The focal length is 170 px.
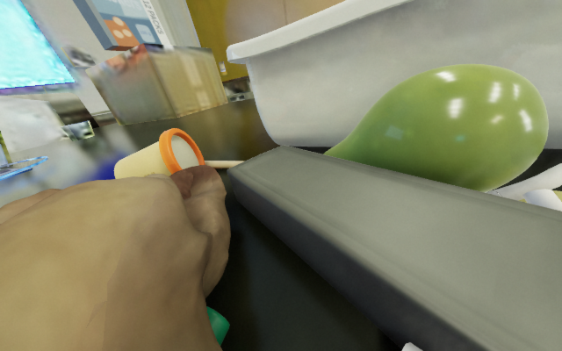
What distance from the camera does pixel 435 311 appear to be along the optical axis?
0.034m

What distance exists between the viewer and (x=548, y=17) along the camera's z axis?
0.079 metres

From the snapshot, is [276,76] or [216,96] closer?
[276,76]

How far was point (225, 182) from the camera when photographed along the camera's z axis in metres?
0.153

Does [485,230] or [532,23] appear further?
[532,23]

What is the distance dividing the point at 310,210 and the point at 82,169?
1.308 feet

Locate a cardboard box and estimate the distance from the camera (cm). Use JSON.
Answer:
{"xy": [128, 94], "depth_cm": 84.8}

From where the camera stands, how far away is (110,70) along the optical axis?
0.814 m

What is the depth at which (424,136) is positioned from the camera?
0.217 ft

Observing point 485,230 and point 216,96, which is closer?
point 485,230

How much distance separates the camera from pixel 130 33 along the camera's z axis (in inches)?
26.75

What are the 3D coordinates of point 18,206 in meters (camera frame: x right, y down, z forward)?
(-0.113, 0.013, 0.073)

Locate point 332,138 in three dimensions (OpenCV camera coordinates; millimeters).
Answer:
(49, -36, 161)

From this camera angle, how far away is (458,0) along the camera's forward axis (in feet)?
0.285

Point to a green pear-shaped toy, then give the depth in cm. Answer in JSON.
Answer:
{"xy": [481, 128], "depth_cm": 5.8}

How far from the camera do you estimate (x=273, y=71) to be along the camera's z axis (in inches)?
5.77

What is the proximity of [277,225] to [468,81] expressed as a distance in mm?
93

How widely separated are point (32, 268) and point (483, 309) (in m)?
0.084

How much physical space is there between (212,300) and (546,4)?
0.645 ft
